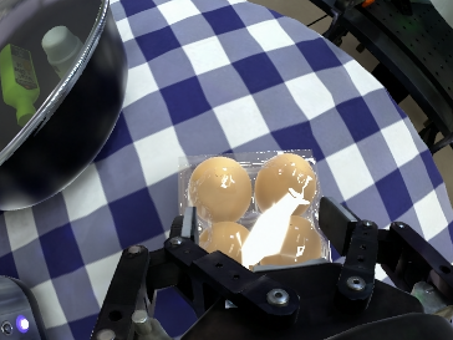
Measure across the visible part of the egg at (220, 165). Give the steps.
Actual span ≈ 2.9 cm
Edge pixels: (194, 170), (237, 163)
Span in pixels = √((237 − 194)² + (170 − 163)²) = 44 px
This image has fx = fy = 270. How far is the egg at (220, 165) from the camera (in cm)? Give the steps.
Distance = focal length × actual span ÷ span in pixels = 270 × 2.9 ÷ 44 = 17.8 cm
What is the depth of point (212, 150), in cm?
23.4
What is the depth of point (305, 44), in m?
0.26
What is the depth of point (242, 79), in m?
0.25
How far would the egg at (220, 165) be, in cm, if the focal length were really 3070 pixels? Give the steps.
Distance = focal length × actual span ÷ span in pixels = 3070 × 2.9 ÷ 44 = 202.3 cm
